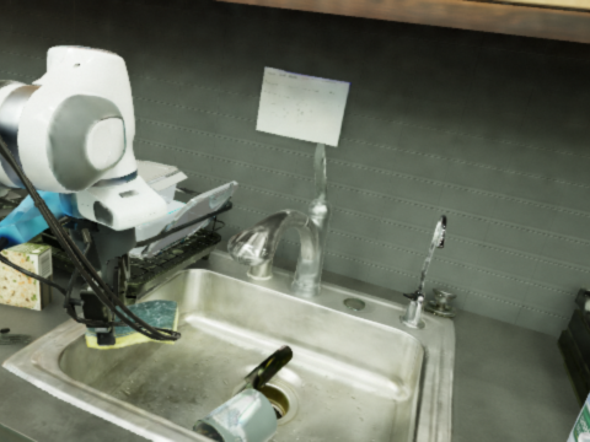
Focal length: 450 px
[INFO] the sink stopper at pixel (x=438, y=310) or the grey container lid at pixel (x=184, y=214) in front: grey container lid
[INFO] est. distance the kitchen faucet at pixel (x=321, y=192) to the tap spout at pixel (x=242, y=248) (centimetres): 26
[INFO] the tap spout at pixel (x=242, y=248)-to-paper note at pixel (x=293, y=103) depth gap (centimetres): 32
